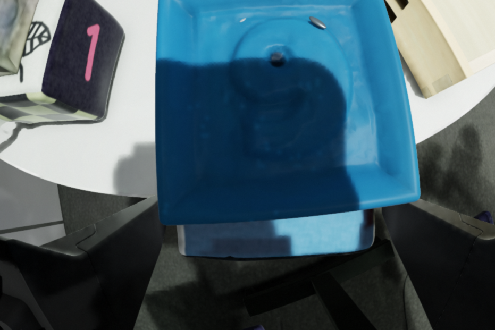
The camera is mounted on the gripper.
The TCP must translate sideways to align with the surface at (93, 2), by 4.3 inches left.
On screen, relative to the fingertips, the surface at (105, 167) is higher.
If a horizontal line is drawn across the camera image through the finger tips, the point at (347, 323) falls below it.
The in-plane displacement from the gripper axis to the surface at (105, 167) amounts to 4.5 inches left and 0.6 inches down.
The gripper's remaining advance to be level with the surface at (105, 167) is 3.1 inches.
